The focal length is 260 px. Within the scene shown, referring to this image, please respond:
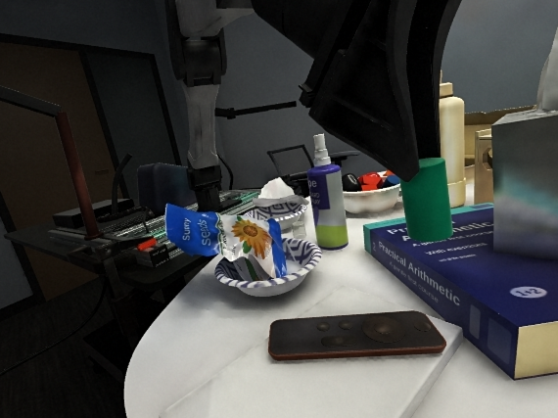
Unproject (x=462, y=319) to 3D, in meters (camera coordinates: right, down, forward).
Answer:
(0.153, 0.094, 0.247)

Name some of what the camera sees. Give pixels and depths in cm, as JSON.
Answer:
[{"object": "white bowl", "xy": [367, 198], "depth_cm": 56.7}, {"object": "green block", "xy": [431, 180], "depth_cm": 19.0}, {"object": "blue snack bag", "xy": [223, 237], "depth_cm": 35.3}, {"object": "spray bottle", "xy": [333, 195], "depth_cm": 42.3}, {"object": "black remote", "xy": [394, 330], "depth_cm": 23.6}]

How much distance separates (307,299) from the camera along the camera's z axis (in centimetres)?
32.9

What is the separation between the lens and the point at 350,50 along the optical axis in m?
0.169

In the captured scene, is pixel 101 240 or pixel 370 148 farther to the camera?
pixel 101 240

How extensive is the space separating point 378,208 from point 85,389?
153.6cm

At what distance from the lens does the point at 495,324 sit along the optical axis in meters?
0.214

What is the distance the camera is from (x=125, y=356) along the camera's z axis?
3.487ft

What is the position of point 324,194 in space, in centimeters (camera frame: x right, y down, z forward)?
(6.6, -2.3, 42.3)

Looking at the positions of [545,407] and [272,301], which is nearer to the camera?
[545,407]

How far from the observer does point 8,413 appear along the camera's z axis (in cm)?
107.3

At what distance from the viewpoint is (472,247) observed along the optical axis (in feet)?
1.020

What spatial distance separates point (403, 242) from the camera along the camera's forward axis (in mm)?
346

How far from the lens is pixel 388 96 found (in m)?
0.181

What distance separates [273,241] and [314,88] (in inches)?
9.24

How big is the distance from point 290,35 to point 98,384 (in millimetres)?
1640

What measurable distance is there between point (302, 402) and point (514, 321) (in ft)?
0.509

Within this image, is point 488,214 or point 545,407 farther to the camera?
point 488,214
